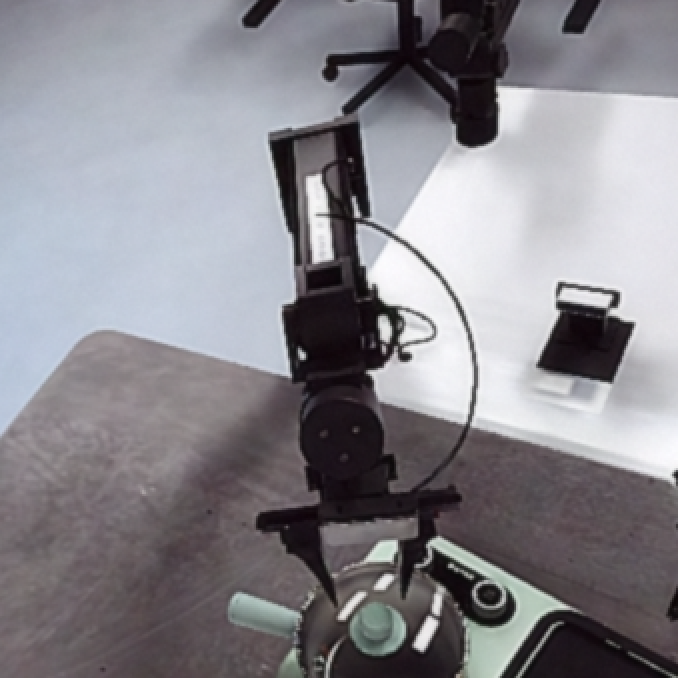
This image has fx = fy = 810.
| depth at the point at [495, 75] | 1.40 meters |
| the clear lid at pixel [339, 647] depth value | 0.72 meters |
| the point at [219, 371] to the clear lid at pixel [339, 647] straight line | 0.57 meters |
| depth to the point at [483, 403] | 1.11 meters |
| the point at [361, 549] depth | 0.97 meters |
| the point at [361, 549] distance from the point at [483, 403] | 0.27 meters |
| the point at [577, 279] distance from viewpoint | 1.24 meters |
